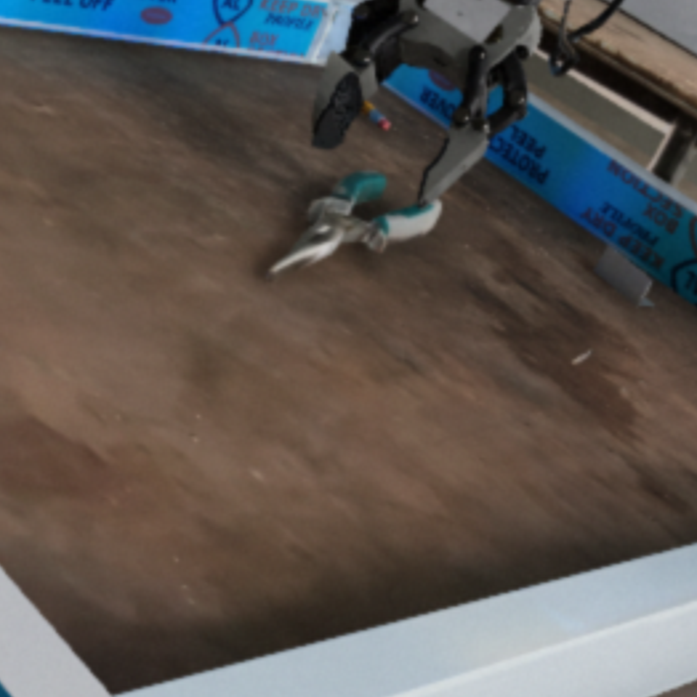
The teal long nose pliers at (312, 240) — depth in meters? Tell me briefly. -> The camera is 0.837 m from the teal long nose pliers at (312, 240).
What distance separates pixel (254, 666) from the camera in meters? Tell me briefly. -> Estimated at 0.417 m.
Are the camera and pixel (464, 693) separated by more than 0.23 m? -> yes
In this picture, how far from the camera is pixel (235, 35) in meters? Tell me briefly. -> The camera is 1.105 m from pixel (235, 35).
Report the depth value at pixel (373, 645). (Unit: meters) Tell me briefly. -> It's roughly 0.451 m from the lens.
